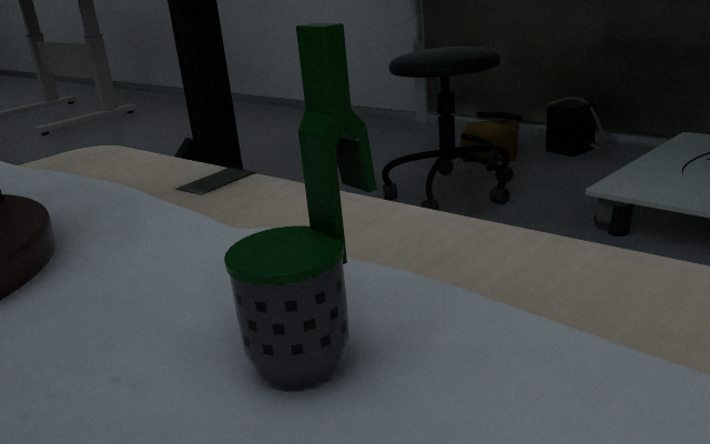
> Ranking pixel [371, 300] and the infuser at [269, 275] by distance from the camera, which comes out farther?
pixel [371, 300]
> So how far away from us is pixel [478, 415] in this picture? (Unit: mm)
approximately 130 millimetres
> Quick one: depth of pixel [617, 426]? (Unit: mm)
approximately 124 millimetres
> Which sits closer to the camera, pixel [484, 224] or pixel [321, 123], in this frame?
pixel [321, 123]
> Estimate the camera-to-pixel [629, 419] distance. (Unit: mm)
approximately 125 millimetres
